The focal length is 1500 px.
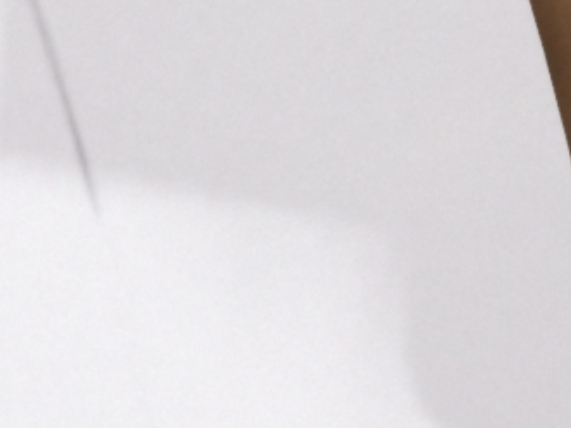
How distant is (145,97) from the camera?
120mm

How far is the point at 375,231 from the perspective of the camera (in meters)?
0.120

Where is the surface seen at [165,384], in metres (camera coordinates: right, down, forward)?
(-0.010, 0.014, 0.122)

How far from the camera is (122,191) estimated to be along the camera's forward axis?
0.396ft

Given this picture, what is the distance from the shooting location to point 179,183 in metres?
0.120

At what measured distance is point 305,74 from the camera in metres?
0.119

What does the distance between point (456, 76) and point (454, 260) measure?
0.57 inches

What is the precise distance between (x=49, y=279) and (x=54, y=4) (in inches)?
0.88

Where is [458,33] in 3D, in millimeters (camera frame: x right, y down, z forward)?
(13, -14, 118)

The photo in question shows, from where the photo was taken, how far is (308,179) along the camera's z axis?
0.120 meters

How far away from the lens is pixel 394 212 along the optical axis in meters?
0.120

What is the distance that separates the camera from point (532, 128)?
11.8cm

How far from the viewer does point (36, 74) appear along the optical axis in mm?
120

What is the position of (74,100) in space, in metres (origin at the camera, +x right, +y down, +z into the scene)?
(-0.017, -0.009, 0.120)
